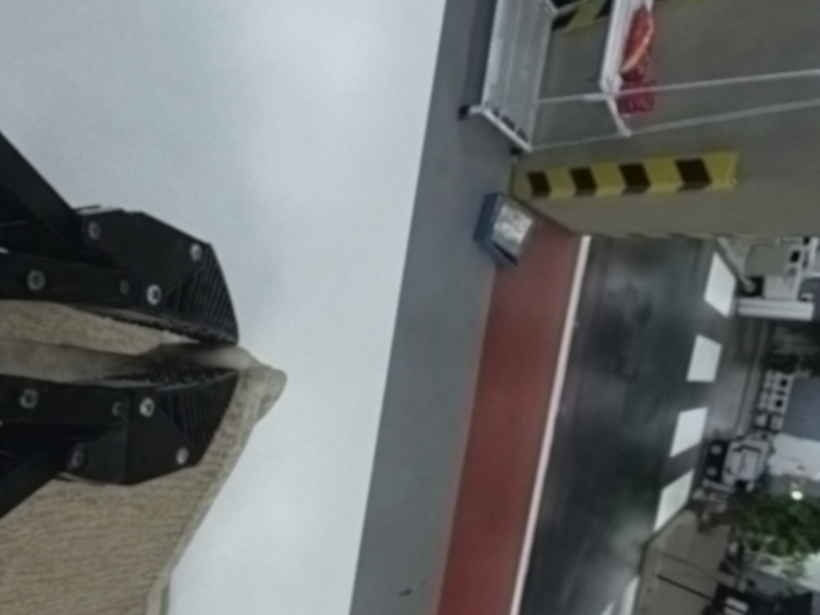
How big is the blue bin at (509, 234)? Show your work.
True size ≈ 24.3 cm
Edges: (479, 216), (530, 242)
Apparent size = √((530 − 479)² + (242 − 216)²) = 57 px
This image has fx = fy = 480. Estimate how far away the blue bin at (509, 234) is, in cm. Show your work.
Depth = focal length × true size ÷ apparent size = 480 × 24.3 ÷ 57 = 204.6 cm
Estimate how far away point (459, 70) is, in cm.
167.5
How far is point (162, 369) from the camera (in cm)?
18.5
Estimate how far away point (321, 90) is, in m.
0.36
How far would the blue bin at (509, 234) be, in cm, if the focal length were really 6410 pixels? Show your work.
Depth = focal length × true size ÷ apparent size = 6410 × 24.3 ÷ 57 = 2732.7 cm
